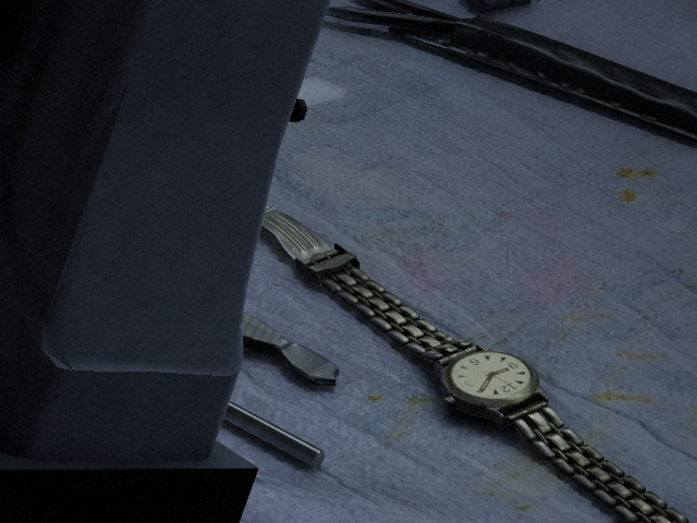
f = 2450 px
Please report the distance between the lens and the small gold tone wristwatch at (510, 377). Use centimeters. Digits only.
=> 68.9
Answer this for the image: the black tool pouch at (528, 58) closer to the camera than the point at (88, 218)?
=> No.
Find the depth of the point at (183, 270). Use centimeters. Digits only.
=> 41.1
